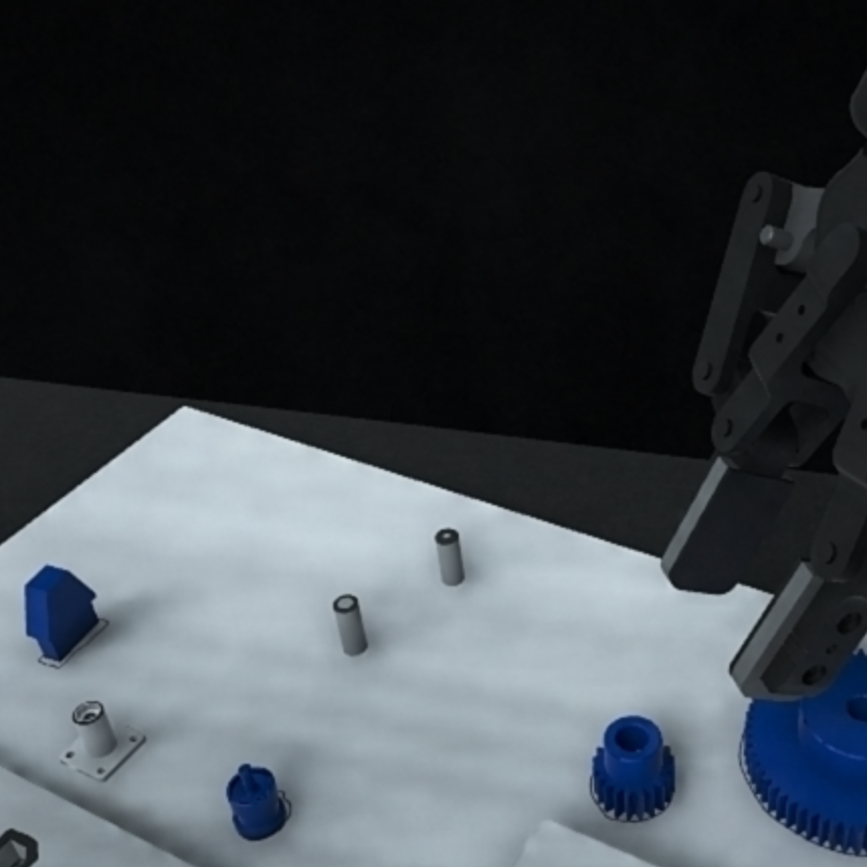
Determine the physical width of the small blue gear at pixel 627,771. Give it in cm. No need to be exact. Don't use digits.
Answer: two centimetres
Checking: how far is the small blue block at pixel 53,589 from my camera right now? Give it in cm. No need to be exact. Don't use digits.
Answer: thirty-seven centimetres
